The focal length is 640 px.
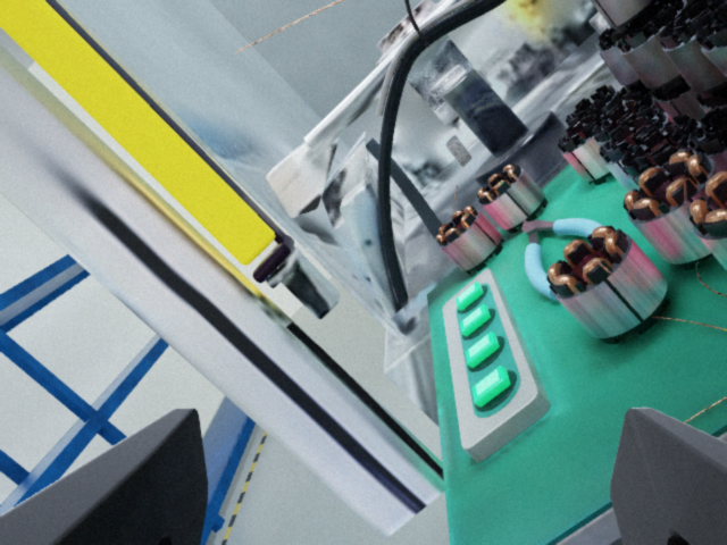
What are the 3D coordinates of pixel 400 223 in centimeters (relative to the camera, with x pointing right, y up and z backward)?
(4.6, 6.1, -79.0)

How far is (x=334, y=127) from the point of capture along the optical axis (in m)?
0.426

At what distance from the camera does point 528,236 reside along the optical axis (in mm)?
404

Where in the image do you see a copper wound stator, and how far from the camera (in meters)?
(593, 276), 0.242 meters

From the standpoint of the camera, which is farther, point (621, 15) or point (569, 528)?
point (621, 15)

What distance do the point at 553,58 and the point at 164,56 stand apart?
53.0cm

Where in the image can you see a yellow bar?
(175, 153)

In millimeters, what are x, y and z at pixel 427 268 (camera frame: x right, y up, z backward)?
(58, 4, -583)

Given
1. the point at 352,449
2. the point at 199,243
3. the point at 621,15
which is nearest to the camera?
the point at 621,15

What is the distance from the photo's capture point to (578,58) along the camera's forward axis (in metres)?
0.775

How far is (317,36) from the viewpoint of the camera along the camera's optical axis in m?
0.838

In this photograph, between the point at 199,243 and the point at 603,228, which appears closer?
the point at 603,228

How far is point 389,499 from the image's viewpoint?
0.460 meters

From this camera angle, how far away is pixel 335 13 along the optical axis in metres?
0.827

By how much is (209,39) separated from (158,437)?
0.677m

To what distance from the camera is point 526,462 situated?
0.242 metres

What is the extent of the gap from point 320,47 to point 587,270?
0.682m

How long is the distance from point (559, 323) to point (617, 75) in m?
0.162

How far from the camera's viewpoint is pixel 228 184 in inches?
15.31
